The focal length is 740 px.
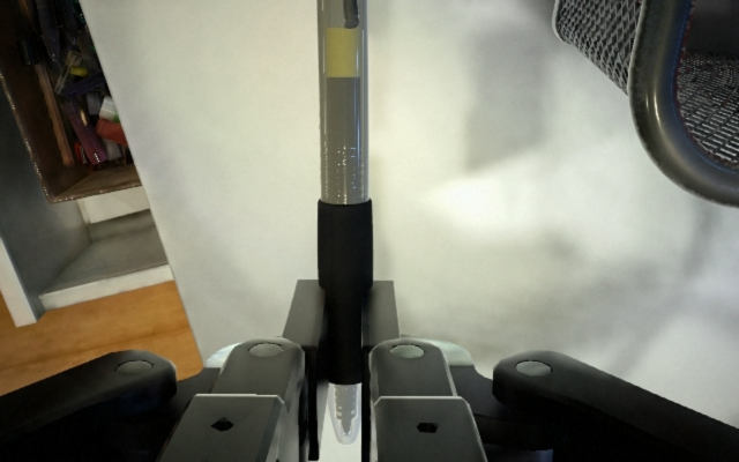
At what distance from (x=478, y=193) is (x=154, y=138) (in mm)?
97

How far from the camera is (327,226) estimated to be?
0.146 metres

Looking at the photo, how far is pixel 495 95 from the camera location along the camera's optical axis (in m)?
0.213

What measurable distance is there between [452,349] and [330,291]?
3.1 centimetres

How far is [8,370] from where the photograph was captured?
105.2cm

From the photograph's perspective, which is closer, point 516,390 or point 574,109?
point 516,390

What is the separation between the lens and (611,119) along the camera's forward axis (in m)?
0.216

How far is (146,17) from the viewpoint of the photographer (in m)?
0.205

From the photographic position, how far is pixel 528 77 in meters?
0.212

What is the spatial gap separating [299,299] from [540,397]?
0.187 feet

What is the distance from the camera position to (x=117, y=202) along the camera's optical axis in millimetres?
620

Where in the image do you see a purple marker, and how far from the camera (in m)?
(87, 134), 0.531 m

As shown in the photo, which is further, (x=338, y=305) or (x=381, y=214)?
(x=381, y=214)

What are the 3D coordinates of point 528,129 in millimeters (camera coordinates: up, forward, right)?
(30, 216, 46)

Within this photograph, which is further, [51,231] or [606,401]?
[51,231]

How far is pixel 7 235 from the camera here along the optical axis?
50.2cm

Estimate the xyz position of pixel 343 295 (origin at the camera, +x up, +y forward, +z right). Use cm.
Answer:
(-1.3, 14.9, -0.5)

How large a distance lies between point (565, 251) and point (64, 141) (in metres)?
0.421
